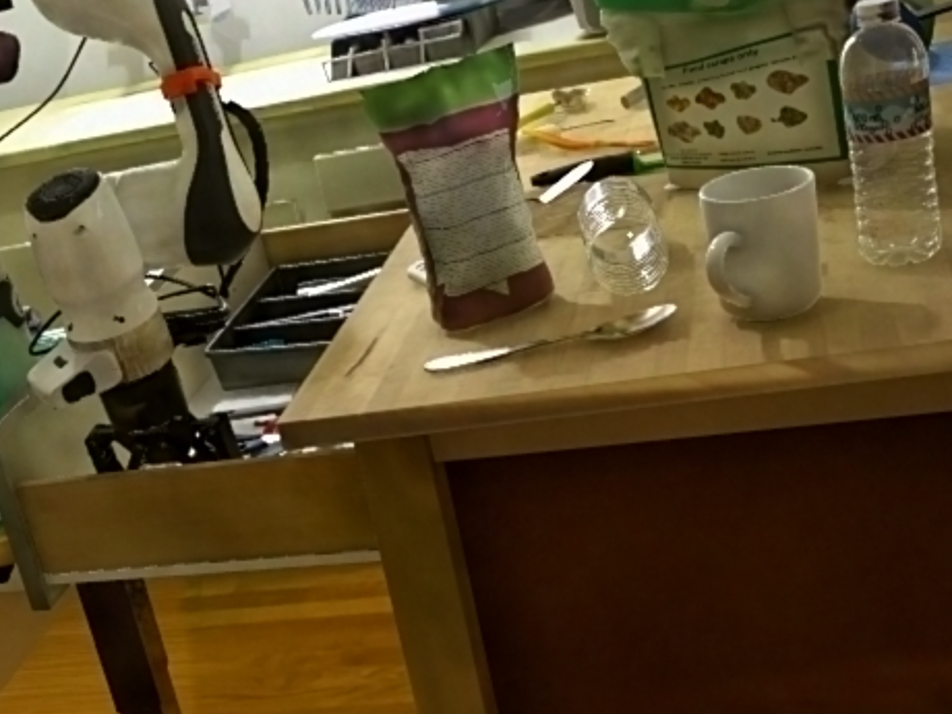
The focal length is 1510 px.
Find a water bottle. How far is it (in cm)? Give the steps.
Location: (903, 164)
Opposite edges: (880, 23), (900, 264)
Apparent span = √((900 − 880)² + (264 − 23)²) = 242 px
Real span ≈ 17.9 cm
Depth = focal length × real span / apparent span = 1510 × 17.9 / 242 = 111.7 cm
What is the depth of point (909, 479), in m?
1.157
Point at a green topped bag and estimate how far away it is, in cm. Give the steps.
Location: (499, 251)
Opposite edges: (435, 66), (515, 312)
Apparent span = √((515 − 435)² + (312 − 66)²) = 259 px
Real span ≈ 20.8 cm
Depth = focal length × real span / apparent span = 1510 × 20.8 / 259 = 121.3 cm
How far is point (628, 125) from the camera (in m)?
1.772
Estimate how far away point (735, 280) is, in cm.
109.2
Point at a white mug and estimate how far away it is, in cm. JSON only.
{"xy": [758, 230], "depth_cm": 106.6}
